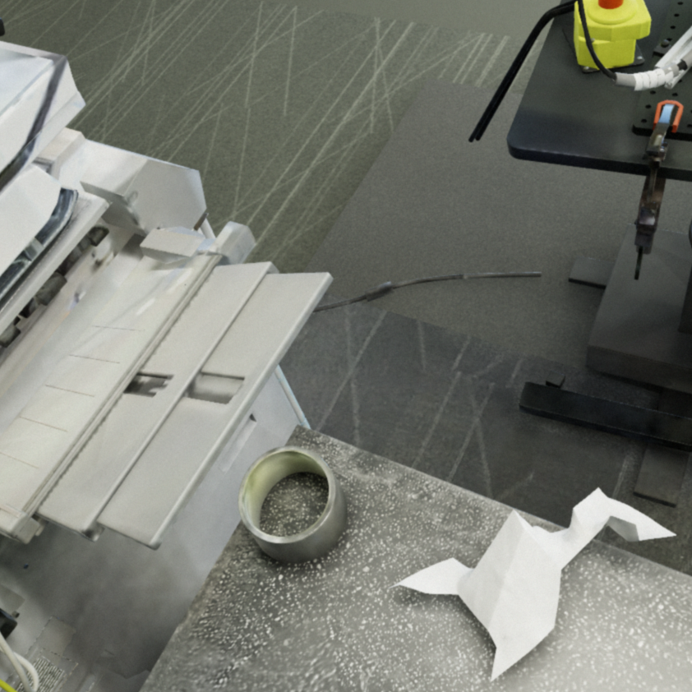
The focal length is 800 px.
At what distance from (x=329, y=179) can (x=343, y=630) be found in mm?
1690

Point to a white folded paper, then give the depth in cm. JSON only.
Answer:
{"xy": [516, 618], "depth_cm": 57.0}

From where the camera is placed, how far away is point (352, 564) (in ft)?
2.163

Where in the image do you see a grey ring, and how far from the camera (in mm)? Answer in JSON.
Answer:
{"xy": [250, 511], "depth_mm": 671}

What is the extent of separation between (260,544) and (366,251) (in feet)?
4.588

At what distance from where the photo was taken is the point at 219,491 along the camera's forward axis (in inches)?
51.58

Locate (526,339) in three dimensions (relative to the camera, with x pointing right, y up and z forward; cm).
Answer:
(40.1, 1.6, 175.7)

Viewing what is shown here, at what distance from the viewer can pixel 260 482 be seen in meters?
0.689

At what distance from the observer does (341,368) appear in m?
1.814

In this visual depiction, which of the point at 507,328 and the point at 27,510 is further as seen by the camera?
the point at 507,328

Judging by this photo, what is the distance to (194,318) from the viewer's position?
2.760 feet

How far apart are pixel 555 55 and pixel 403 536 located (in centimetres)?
69.1

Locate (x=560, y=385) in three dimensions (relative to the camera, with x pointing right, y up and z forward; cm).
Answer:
(45.3, -8.4, 166.6)

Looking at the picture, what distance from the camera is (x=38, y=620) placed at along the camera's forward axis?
101.7 cm

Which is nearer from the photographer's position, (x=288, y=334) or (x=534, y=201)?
(x=288, y=334)

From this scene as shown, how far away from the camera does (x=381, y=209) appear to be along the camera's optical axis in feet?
6.771

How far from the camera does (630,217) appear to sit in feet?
6.187

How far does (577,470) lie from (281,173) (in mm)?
1172

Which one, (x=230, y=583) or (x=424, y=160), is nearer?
(x=230, y=583)
